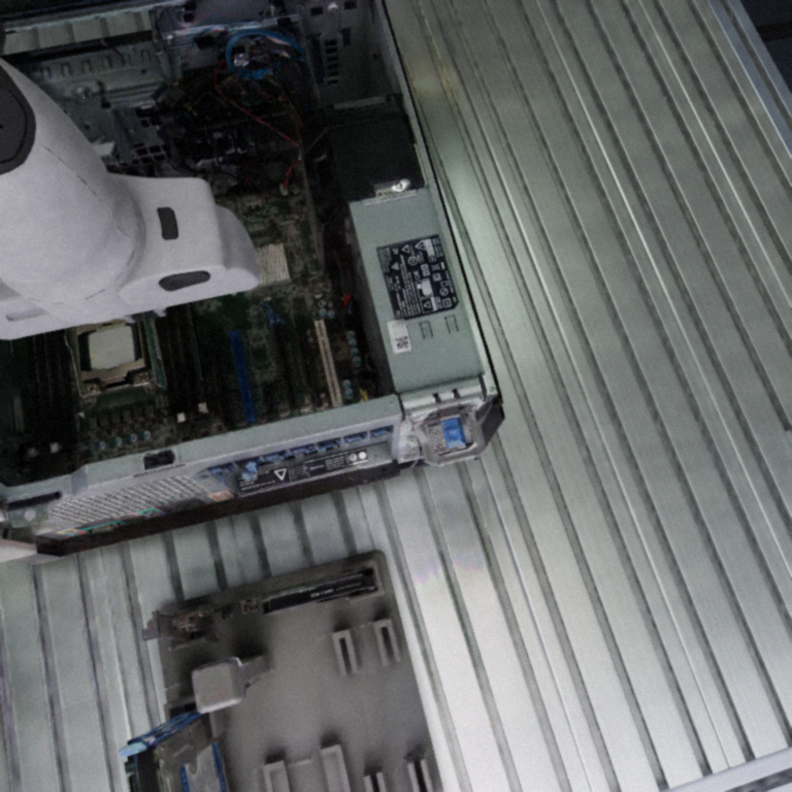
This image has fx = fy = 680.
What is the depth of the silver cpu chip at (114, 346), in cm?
62.3
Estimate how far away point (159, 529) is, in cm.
61.1
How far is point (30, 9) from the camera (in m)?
0.586
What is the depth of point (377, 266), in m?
0.525
